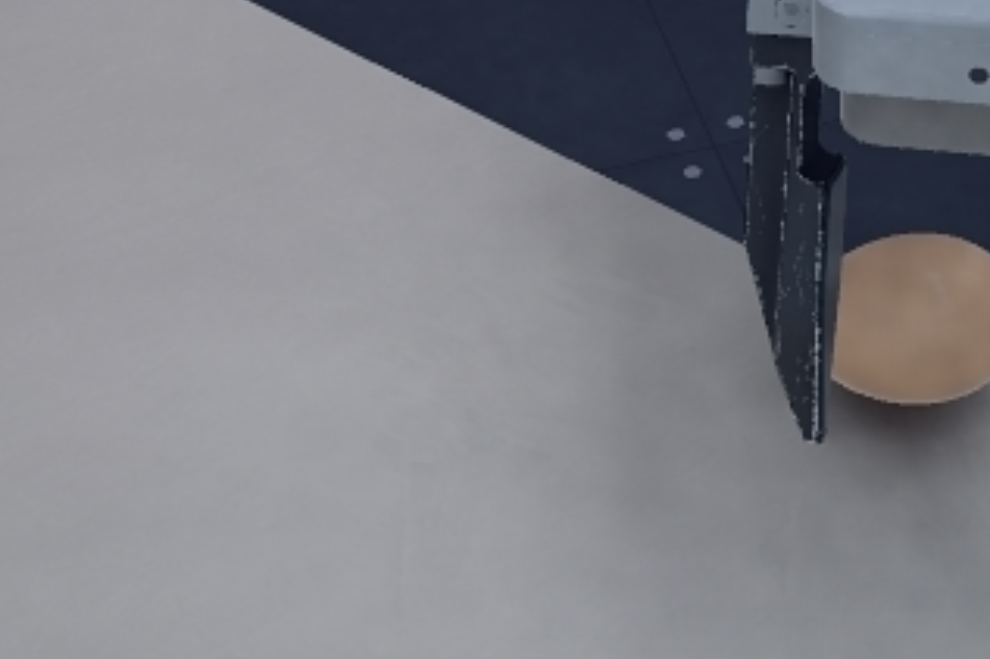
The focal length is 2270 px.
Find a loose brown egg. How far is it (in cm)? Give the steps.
Pixel: (919, 341)
Edge pixels: (927, 235), (927, 402)
Apparent size = 402 - 235 = 167 px
Real size ≈ 3.8 cm
Distance = focal length × real size / apparent size = 2270 × 3.8 / 167 = 51.7 cm
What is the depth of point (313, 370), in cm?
55.7
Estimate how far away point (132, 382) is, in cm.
55.9
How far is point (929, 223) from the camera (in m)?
1.799
